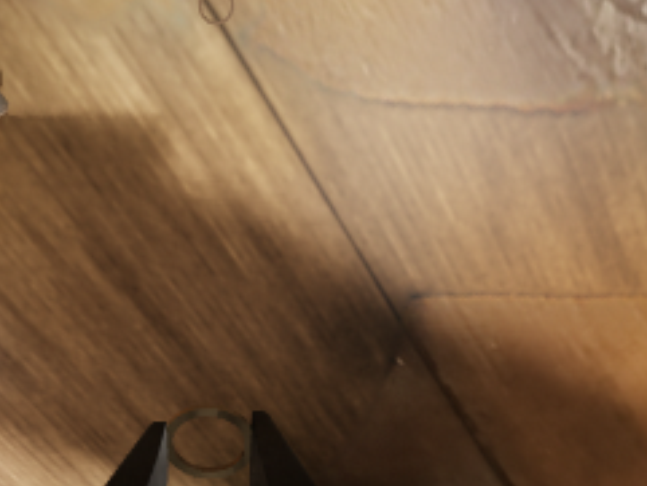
(1) Give me the depth of the surface at x=132, y=412.
A. 17.9 cm B. 9.8 cm
Solution: A
(2) Give me the depth of the thin ring washer at x=178, y=463.
A. 6.7 cm B. 10.7 cm C. 4.1 cm
Solution: B
(3) Give me the depth of the surface at x=428, y=304.
A. 7.6 cm B. 18.0 cm C. 11.7 cm
Solution: B
